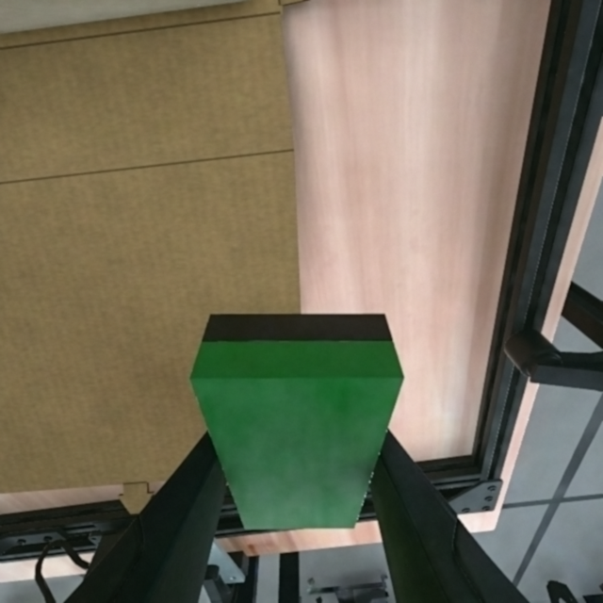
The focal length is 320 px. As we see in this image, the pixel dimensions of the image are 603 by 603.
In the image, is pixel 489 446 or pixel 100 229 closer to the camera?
pixel 100 229

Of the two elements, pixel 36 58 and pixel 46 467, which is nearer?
pixel 36 58

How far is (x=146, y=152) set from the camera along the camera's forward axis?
0.472ft

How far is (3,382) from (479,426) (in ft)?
1.120

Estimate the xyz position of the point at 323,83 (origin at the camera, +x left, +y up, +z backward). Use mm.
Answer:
(-10, 101, -147)

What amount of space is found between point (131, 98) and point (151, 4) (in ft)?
0.115

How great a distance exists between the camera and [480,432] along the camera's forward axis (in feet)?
0.929

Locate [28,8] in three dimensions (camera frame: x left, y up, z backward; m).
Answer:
(0.093, 0.100, -0.109)

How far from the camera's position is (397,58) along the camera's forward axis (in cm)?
14.3

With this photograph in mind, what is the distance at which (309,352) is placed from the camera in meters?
0.067

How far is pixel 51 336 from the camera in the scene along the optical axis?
0.165 metres

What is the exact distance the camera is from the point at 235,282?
157mm

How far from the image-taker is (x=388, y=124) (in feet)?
0.515

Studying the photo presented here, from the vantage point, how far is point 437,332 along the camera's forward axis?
229 millimetres

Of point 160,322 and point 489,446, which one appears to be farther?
point 489,446

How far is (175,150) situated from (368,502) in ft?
1.227

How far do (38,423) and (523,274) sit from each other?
0.934 feet
